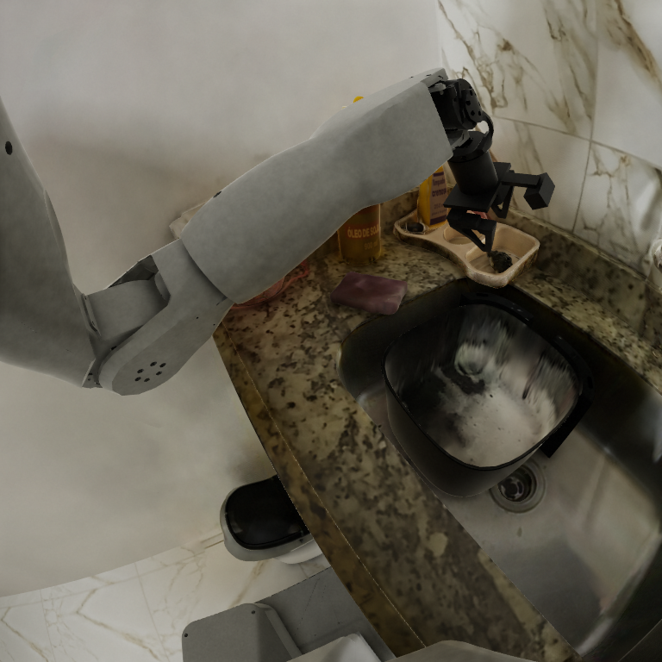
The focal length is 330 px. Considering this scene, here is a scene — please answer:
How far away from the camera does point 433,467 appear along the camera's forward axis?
34.4 centimetres

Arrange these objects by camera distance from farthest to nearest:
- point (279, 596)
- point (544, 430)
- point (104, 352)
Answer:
point (279, 596) → point (544, 430) → point (104, 352)

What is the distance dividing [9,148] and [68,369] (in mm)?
172

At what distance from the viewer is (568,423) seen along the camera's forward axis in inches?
13.00

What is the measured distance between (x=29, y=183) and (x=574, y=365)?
534 mm

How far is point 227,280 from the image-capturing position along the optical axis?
0.265 metres

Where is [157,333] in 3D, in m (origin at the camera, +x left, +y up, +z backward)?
(0.151, -0.002, -0.255)

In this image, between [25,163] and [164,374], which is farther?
[164,374]

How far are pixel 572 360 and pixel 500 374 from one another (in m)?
0.154

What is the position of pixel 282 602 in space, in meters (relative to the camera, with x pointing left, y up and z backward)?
(0.121, -0.674, -0.603)

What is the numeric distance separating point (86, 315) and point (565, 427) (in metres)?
0.544

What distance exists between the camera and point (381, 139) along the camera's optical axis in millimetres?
250

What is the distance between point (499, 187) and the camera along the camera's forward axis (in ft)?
1.162

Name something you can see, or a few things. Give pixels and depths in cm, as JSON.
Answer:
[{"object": "purple sponge", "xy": [367, 290], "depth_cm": 44.2}, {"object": "black air fryer basket", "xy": [477, 417], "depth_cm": 45.1}]

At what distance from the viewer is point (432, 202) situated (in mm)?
557

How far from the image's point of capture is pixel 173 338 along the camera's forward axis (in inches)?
10.82

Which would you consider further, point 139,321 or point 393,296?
point 393,296

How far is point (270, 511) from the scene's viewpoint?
645 mm
